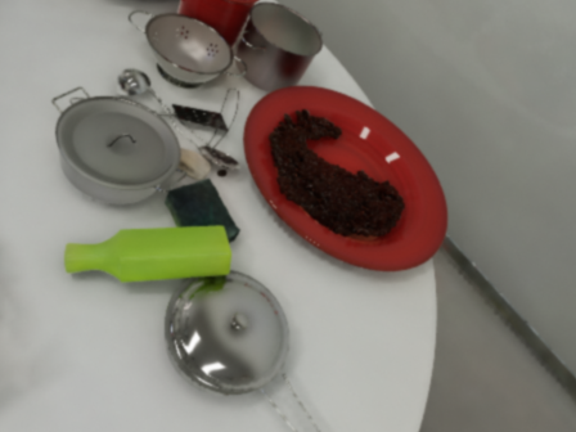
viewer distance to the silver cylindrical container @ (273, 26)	23.8 inches
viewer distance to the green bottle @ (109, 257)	13.6 inches
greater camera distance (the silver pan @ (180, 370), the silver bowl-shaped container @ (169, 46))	The silver bowl-shaped container
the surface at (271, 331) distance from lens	14.3 inches
